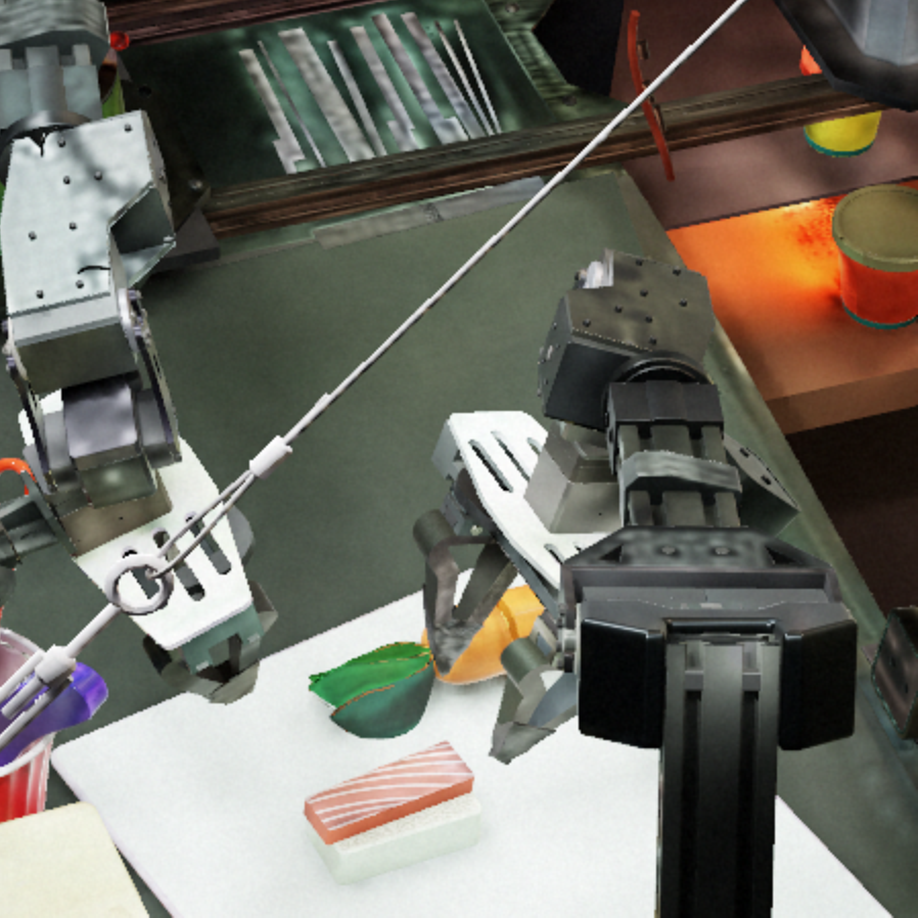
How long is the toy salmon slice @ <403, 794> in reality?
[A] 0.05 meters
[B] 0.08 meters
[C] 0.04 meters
B
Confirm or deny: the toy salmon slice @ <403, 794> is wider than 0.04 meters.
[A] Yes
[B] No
B
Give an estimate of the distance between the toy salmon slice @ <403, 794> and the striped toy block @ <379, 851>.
0.03 meters.
